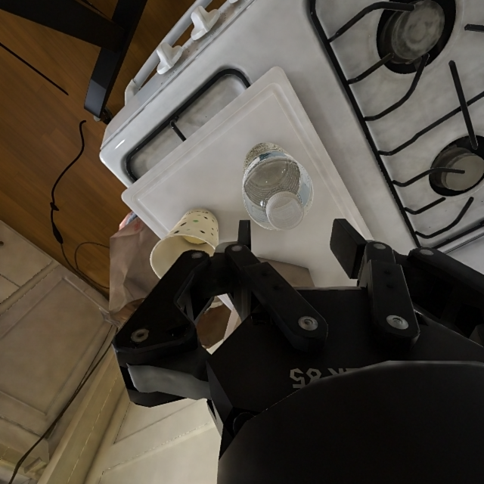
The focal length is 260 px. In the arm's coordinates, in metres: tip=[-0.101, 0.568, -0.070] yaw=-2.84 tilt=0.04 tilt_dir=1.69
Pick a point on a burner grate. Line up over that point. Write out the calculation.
Burner grate: pixel (392, 6)
Where the gripper would land: (284, 216)
Gap right in the image ≈ 0.142 m
Gap up in the image ≈ 0.167 m
Image right, in the arm's axes = (cos(yaw), sin(yaw)) = (cos(-2.84), sin(-2.84)) = (-0.955, -0.297)
Image up, in the arm's axes = (-sin(yaw), cos(yaw)) = (0.297, -0.955)
Move = gap right × image right + gap up × image up = 0.142 × (-0.955, -0.297) + 0.167 × (0.297, -0.955) = (-0.086, -0.202) m
Goal = tip + move = (-0.101, 0.568) + (-0.086, -0.202) = (-0.187, 0.366) m
Length of the move = √((-0.086)² + (-0.202)²) = 0.220 m
Lined up to begin with (within 0.02 m)? 0.220 ≥ 0.02, so no
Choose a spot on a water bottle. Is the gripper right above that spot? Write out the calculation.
Water bottle: pixel (265, 176)
Where the gripper would land: (284, 216)
Gap right in the image ≈ -0.012 m
Gap up in the image ≈ 0.022 m
Image right, in the arm's axes = (cos(yaw), sin(yaw)) = (cos(-2.84), sin(-2.84)) = (-0.955, -0.297)
Image up, in the arm's axes = (-sin(yaw), cos(yaw)) = (0.297, -0.955)
Move = gap right × image right + gap up × image up = -0.012 × (-0.955, -0.297) + 0.022 × (0.297, -0.955) = (0.018, -0.017) m
Goal = tip + move = (-0.101, 0.568) + (0.018, -0.017) = (-0.083, 0.551) m
Length of the move = √(0.018² + (-0.017)²) = 0.025 m
Lined up (within 0.02 m)? 0.025 ≥ 0.02, so no
